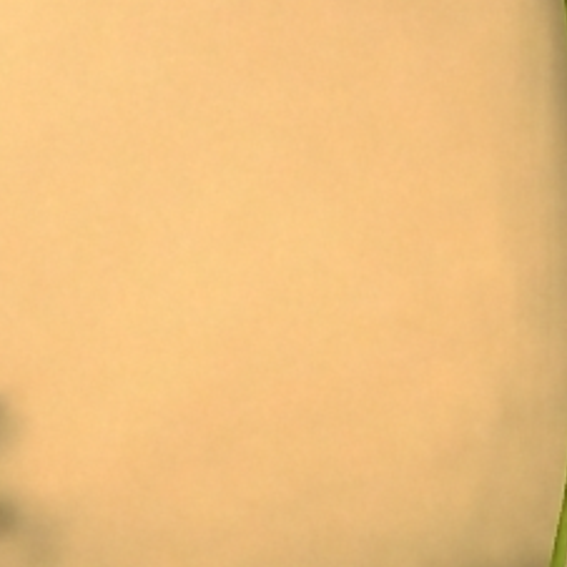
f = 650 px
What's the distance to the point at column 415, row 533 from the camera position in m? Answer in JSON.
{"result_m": 0.226}
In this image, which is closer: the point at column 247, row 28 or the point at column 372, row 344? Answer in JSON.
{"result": "point at column 247, row 28"}
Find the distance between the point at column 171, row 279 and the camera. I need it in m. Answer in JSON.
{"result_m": 0.190}
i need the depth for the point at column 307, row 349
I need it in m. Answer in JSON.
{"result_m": 0.200}
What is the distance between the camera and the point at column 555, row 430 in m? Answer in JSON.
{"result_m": 0.217}
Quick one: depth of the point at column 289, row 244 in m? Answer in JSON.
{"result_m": 0.190}
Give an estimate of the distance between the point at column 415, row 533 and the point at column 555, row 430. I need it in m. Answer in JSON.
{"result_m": 0.065}
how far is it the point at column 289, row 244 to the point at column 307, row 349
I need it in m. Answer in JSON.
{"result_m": 0.034}
